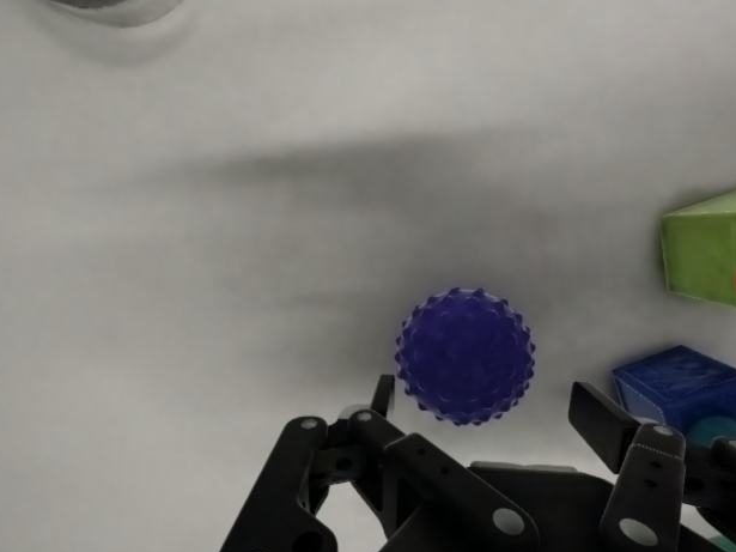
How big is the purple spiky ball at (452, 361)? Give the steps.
Real size ~ 7.7 cm
Edge pixels: (401, 379), (530, 334)
Size in pixels = sqrt((530 - 401)**2 + (379 - 334)**2) = 137 px
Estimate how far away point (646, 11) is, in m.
0.177
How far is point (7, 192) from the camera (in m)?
0.228
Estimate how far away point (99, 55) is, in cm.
19.9
